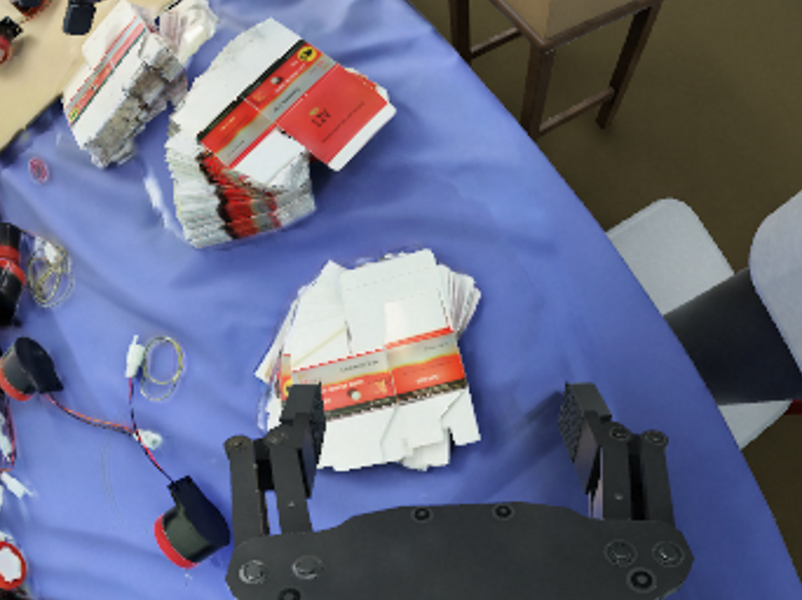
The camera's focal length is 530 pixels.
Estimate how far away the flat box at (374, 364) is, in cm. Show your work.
Real span ≈ 15.6 cm
Endpoints: (351, 269), (398, 459)
Apparent span = √((398 - 351)² + (459 - 269)²) = 196 px
Distance = focal length × real span / apparent span = 530 × 15.6 / 196 = 42.2 cm
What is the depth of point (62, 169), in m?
0.512
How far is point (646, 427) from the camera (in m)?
0.389
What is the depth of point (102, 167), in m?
0.503
